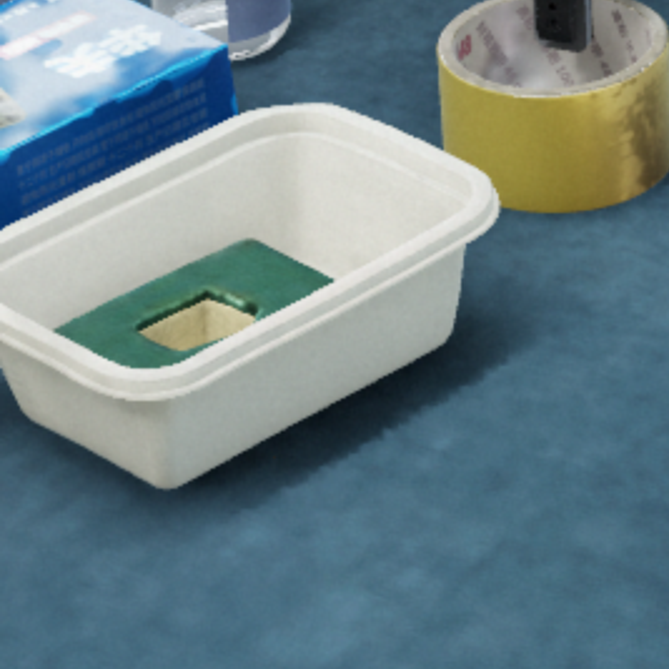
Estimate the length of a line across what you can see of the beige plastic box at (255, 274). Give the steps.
True span ≈ 18.5 cm
Edges: (15, 395), (473, 166)
Span in pixels = √((473 − 15)² + (395 − 166)²) = 512 px
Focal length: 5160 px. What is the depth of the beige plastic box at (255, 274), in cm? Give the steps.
Depth = focal length × true span / span in pixels = 5160 × 18.5 / 512 = 186.4 cm
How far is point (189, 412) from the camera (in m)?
1.80
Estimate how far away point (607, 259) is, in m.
1.96
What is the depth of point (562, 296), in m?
1.93
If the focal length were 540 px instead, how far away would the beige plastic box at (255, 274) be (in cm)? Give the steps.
Depth = focal length × true span / span in pixels = 540 × 18.5 / 512 = 19.5 cm
